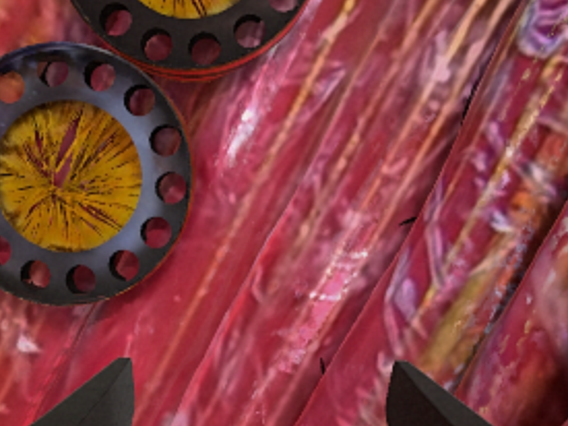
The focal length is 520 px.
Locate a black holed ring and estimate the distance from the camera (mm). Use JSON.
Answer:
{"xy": [58, 296], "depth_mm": 329}

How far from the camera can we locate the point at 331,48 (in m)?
0.346

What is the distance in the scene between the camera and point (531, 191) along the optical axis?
0.283 metres

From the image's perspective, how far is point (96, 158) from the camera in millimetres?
335

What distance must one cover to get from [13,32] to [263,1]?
162mm

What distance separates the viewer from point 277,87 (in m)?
0.338

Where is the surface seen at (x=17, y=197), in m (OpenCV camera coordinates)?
(-0.176, -0.009, 0.332)

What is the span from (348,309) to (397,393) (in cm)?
24.1

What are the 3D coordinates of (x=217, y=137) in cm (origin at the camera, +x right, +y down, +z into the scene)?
(-4.4, -4.8, 33.6)

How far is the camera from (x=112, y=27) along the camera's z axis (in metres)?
0.345

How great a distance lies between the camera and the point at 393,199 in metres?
0.346

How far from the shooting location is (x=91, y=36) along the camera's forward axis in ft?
1.149

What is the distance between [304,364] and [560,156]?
0.638 ft

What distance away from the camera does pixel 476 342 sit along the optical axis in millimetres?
268
